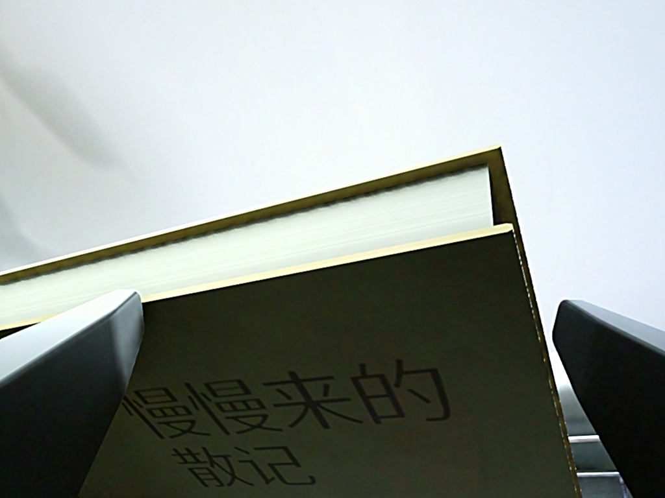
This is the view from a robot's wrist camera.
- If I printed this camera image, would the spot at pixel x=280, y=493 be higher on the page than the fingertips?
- No
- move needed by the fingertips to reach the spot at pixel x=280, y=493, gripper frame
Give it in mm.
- Left 18 millimeters, down 66 millimeters and forward 14 millimeters
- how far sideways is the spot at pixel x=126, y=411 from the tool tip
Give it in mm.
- Left 58 millimeters
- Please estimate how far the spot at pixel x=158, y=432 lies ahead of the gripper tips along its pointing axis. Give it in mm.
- 16 millimeters
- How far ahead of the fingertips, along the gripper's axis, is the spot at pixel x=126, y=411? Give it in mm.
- 16 millimeters
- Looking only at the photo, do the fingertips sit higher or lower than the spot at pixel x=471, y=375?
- Higher
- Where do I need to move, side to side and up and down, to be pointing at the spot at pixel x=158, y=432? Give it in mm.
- Left 51 millimeters and down 44 millimeters
